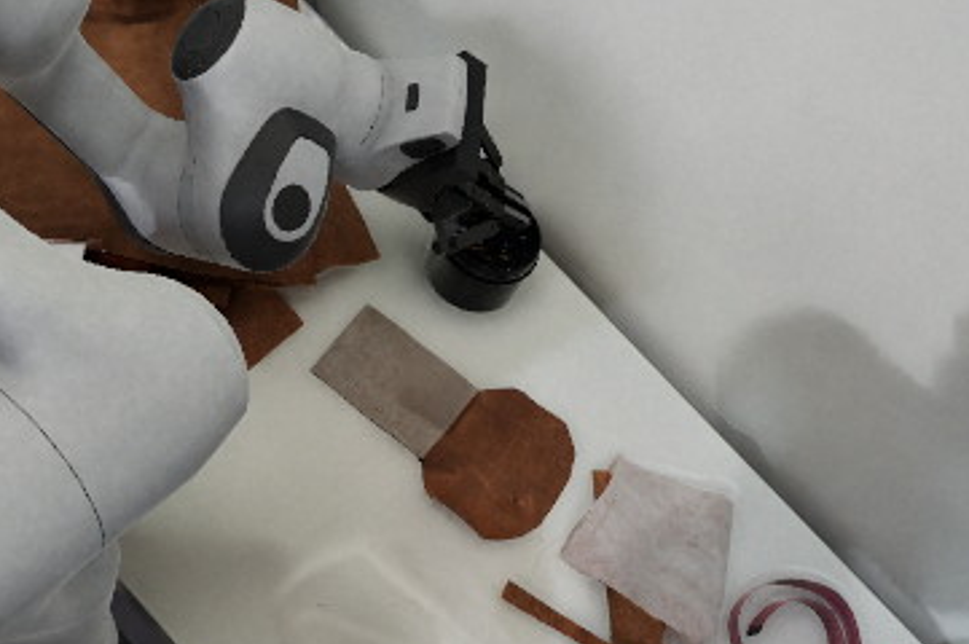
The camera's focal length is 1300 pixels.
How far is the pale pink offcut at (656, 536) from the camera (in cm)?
112.2
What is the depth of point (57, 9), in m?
0.749
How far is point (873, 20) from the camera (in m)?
0.839
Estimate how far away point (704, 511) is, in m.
1.129
